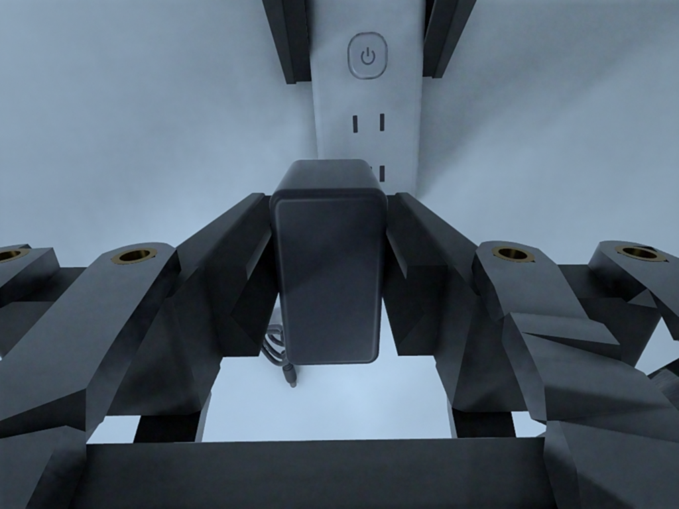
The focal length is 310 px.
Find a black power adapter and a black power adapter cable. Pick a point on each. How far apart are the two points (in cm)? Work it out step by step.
Black power adapter: at (327, 263), depth ≈ 8.0 cm
Black power adapter cable: at (292, 378), depth ≈ 24.1 cm
Gap in the image plane ≈ 10.2 cm
Depth gap = 24.1 - 8.0 = 16.1 cm
Straight-line distance = √(gap in the image plane² + depth gap²) = √(10.2² + 16.1²) = 19.1 cm
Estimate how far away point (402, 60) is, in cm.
13.5
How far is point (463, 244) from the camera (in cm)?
6.3
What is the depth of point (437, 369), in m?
0.06
